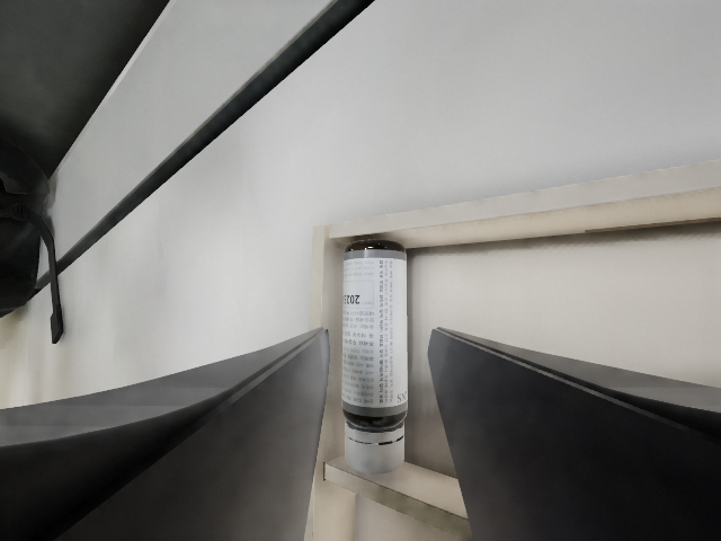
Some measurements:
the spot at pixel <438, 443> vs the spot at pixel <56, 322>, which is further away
The spot at pixel <56, 322> is the farther one.
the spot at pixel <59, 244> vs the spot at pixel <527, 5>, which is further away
The spot at pixel <59, 244> is the farther one.
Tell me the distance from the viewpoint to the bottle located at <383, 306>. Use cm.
I'd say 10.8 cm.
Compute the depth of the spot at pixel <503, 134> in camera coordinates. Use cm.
11.2 cm from the camera.
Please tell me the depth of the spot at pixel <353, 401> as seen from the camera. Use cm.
About 10.7 cm.
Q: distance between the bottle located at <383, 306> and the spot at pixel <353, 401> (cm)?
My estimate is 3.4 cm.
